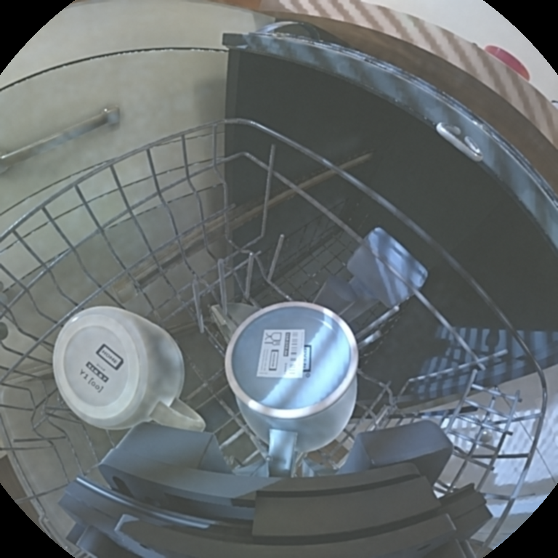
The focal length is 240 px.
Along the camera's viewing axis, the point at (292,447) is 0.105 m out.
Checking the light blue mug located at (280,370) against the point at (244,445), the one with less depth is the light blue mug located at (280,370).
The 3D distance between the white mug located at (104,373) and the light blue mug located at (280,370) comes to 0.113 m.
The dishwasher rack located at (372,282) has a depth from the camera of 0.208 m.
A straight line from the point at (389,374) to the dishwasher rack located at (372,282) would be 0.235 m long.
